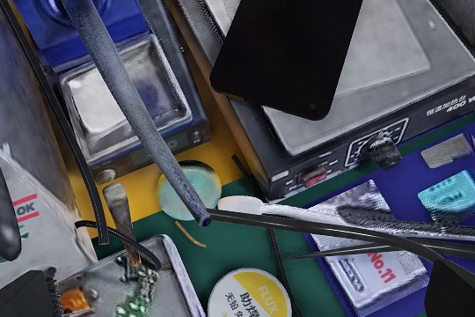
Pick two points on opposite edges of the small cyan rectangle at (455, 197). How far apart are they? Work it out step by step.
Physical span: about 2.7 cm
Edges: (446, 179), (466, 218)
Span in the image = sqrt((466 - 446)^2 + (218 - 179)^2) = 44 px
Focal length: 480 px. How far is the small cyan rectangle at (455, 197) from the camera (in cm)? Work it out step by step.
Distance = focal length * physical span / span in the image = 480 * 2.7 / 44 = 29.5 cm
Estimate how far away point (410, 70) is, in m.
0.292
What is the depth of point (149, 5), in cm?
34.0
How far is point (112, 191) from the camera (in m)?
0.289
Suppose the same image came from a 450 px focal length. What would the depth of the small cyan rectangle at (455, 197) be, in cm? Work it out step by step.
Distance = focal length * physical span / span in the image = 450 * 2.7 / 44 = 27.6 cm
